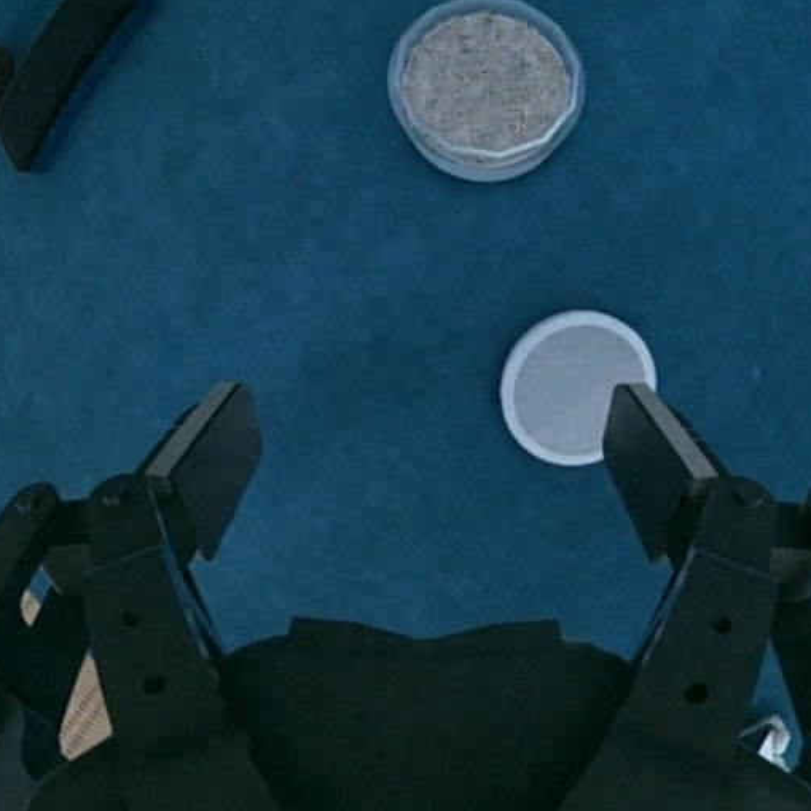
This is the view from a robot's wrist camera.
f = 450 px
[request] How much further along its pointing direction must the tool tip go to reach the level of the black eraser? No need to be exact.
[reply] approx. 7cm
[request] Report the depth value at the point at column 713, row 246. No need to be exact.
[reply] approx. 15cm
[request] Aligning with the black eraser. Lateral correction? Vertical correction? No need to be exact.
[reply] left 17cm, up 12cm
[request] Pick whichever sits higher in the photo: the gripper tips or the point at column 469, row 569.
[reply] the gripper tips
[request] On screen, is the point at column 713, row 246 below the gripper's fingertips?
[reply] no
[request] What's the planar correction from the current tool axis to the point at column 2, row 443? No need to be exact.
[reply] left 31cm, down 9cm
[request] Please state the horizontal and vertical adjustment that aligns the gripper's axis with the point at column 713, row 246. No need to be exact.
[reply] right 11cm, up 3cm
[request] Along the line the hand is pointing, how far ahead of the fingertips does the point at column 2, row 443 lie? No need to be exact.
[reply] approx. 7cm
